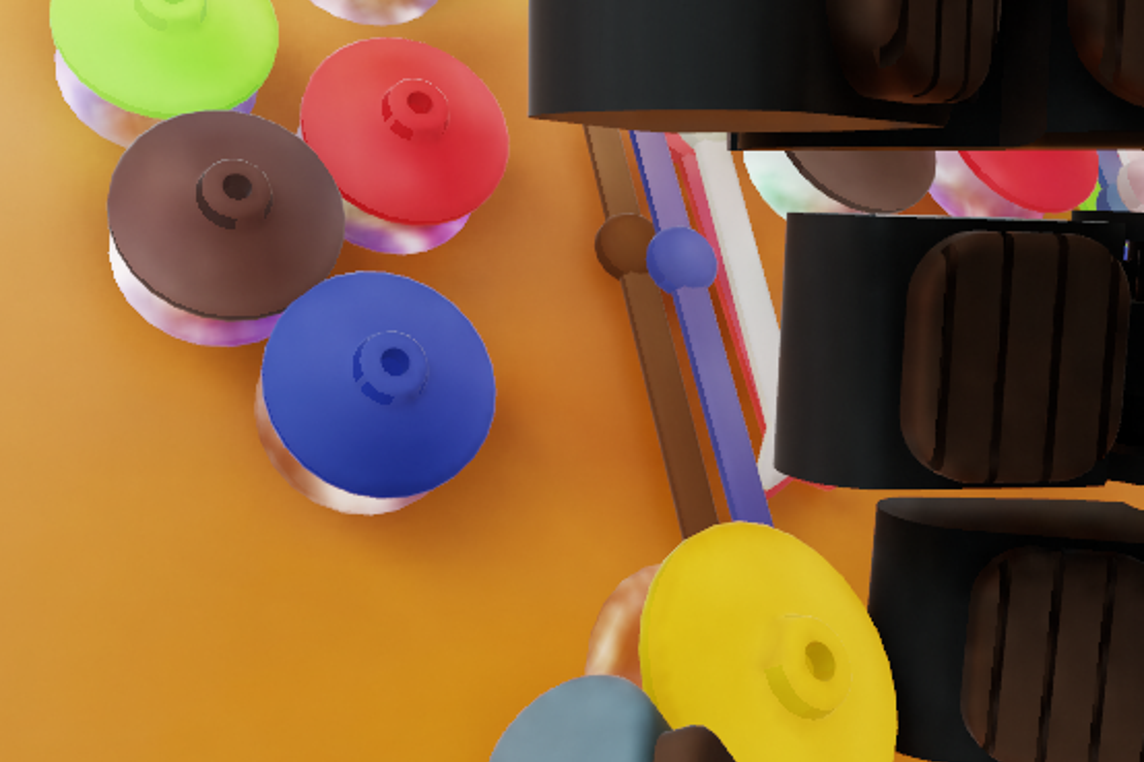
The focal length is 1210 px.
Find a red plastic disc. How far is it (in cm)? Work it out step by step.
Position in the image: (383, 116)
Edges: (359, 41), (452, 234)
Span in the image = sqrt((452 - 359)**2 + (234 - 41)**2) = 214 px
True span ~ 2.5 cm
Depth = focal length * true span / span in the image = 1210 * 2.5 / 214 = 14.1 cm
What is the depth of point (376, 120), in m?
0.13
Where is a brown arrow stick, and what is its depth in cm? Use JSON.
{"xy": [622, 211], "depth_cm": 15.3}
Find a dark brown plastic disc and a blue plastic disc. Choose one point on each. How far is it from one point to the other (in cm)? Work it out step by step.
Dark brown plastic disc: pixel (238, 265), depth ~ 12.2 cm
Blue plastic disc: pixel (372, 432), depth ~ 11.9 cm
Difference in the image plane ~ 2.2 cm
Depth difference = 12.2 - 11.9 = 0.3 cm
Straight-line distance = sqrt(difference in the image plane**2 + depth difference**2) = sqrt(2.2**2 + 0.3**2) = 2.2 cm
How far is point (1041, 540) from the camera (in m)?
0.10
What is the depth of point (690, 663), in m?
0.09
